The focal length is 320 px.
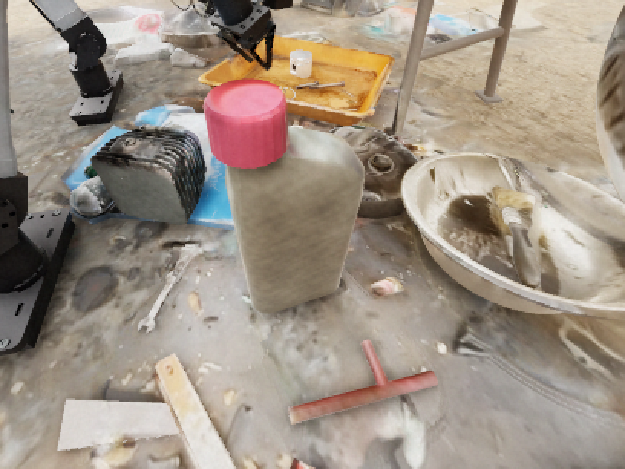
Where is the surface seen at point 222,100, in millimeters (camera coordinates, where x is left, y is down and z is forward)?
(53, -80, 181)

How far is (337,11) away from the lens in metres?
1.020

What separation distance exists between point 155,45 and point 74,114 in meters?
0.374

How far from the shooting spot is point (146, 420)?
0.310 metres

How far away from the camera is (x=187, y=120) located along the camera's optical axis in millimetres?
607

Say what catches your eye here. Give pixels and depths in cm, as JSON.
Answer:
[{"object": "grey bottle", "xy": [287, 264], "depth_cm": 30.2}, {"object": "wooden strip", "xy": [201, 434], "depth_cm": 30.3}, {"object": "brush", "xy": [520, 207], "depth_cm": 44.9}]

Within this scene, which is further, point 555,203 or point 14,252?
point 555,203

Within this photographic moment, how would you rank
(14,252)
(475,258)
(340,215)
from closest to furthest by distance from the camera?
(340,215) < (14,252) < (475,258)

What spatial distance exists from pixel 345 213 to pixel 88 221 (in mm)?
403

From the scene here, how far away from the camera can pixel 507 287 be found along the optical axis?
1.026 ft

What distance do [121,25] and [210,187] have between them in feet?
2.755

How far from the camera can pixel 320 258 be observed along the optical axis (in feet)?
1.040

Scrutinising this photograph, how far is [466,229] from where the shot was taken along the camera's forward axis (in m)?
0.477

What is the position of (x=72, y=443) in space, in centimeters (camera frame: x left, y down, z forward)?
(22.1, 19.0, 29.4)

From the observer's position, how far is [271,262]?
0.950ft

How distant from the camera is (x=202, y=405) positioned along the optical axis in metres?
0.320

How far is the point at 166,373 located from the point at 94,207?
0.266 metres
